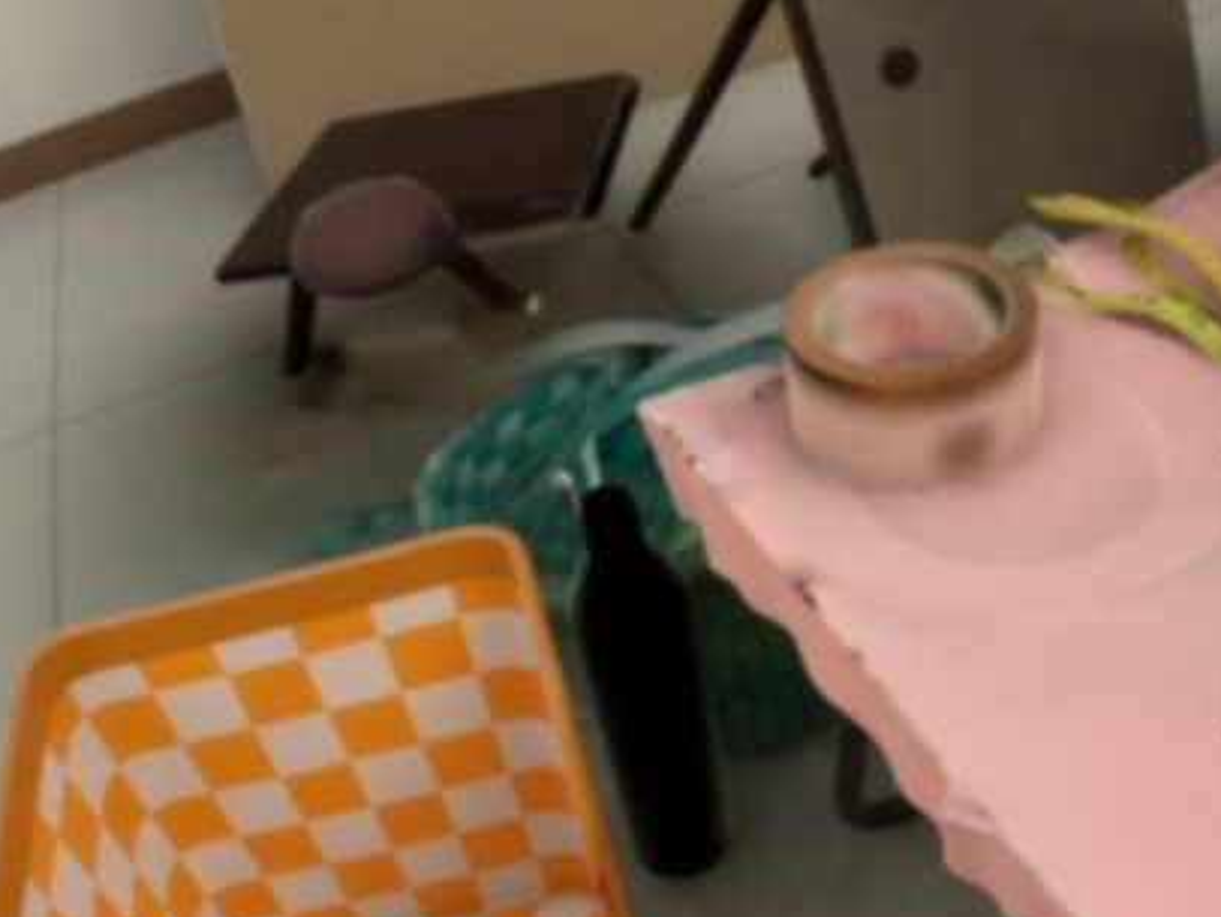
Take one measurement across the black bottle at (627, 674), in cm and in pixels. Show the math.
Real size ≈ 5.8 cm
Endpoints: (584, 682), (703, 660)
Size in the image = √((703 - 584)² + (682 - 660)²) = 121 px
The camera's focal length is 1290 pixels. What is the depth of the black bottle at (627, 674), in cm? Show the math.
Depth = focal length · real size / size in the image = 1290 · 5.8 / 121 = 61.8 cm
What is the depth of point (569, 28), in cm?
151.0
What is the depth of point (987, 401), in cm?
43.7
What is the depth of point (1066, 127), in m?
0.81
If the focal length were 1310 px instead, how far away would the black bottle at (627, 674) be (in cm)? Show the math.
Depth = focal length · real size / size in the image = 1310 · 5.8 / 121 = 62.8 cm
